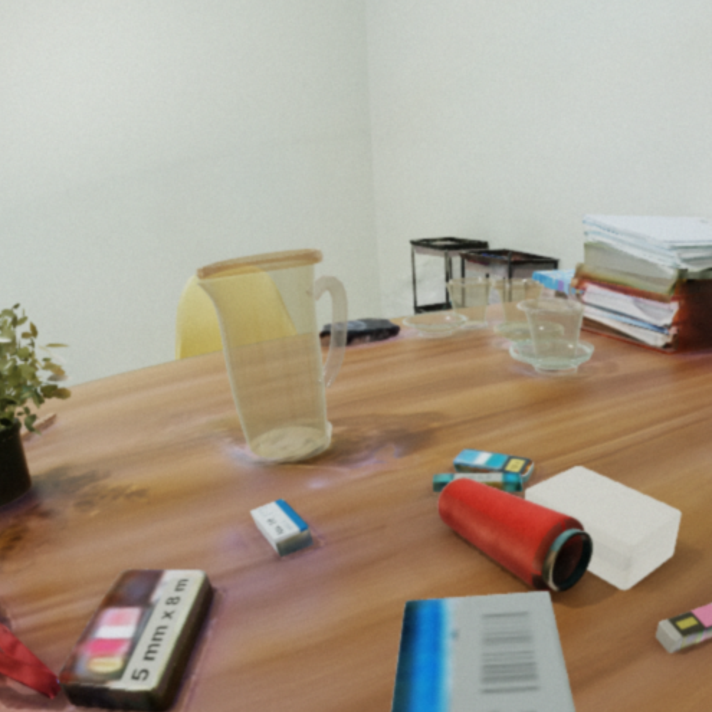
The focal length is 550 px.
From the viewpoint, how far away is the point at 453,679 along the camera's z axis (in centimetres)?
9.9

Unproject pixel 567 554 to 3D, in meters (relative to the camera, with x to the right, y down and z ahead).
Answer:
(0.129, 0.121, 0.307)

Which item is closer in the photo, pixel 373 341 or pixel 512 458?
pixel 512 458

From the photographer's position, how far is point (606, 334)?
913 mm

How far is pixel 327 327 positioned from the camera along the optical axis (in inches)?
41.20

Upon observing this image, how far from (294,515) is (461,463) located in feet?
0.522

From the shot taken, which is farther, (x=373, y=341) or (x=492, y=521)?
(x=373, y=341)

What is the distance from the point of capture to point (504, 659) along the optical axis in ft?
0.339

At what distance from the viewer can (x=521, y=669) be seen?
9.9cm

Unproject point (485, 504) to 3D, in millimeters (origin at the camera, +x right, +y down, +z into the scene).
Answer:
(86, 98, 351)

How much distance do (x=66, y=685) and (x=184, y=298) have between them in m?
1.616

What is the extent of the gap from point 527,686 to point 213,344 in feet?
5.960

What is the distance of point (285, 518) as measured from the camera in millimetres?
409

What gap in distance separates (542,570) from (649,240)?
0.683 m

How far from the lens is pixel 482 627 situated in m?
0.115

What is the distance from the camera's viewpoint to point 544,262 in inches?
60.10

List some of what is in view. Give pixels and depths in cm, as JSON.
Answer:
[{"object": "flat printed case", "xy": [170, 612], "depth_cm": 30.8}, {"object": "pitcher", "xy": [256, 363], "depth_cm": 50.7}, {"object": "red cylinder", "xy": [515, 544], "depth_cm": 31.2}]
